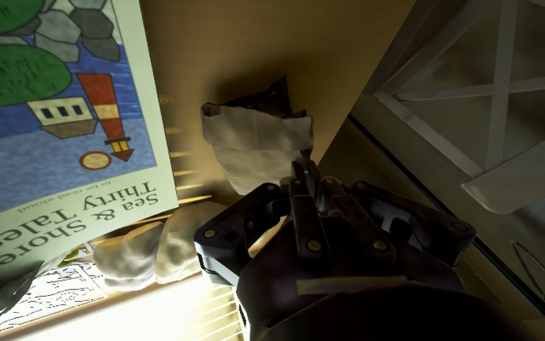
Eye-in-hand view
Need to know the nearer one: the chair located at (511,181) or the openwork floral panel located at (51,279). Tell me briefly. It's the openwork floral panel.
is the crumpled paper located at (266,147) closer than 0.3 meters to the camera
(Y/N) Y
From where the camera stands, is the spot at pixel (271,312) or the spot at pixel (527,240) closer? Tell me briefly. That's the spot at pixel (271,312).
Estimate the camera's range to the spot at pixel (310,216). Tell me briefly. Looks like 0.088 meters.
